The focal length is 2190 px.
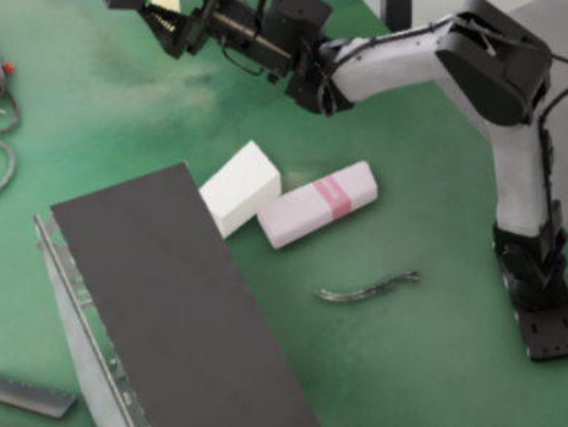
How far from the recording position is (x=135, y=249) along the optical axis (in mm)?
2371

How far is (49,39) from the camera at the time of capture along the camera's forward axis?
306.7 centimetres

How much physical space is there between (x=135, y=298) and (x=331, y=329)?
463 millimetres

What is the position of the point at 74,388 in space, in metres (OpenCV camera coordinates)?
(-0.258, 0.215, 2.686)

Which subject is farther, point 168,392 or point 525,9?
point 525,9

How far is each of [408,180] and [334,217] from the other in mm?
120

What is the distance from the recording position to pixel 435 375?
2683 millimetres

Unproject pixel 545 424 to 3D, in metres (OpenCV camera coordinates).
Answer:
(0.315, 0.254, 2.633)

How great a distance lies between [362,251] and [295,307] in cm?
12.4

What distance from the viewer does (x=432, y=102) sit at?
297.2cm

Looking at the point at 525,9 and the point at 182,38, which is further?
the point at 525,9

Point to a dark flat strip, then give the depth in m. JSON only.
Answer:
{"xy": [46, 407], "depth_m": 2.657}

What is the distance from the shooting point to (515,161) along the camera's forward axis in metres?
2.545

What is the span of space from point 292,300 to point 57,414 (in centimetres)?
33.6

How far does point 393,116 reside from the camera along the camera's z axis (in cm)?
295.7

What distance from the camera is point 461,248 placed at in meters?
2.809

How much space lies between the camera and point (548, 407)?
2649 millimetres

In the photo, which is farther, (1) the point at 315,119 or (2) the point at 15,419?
(1) the point at 315,119
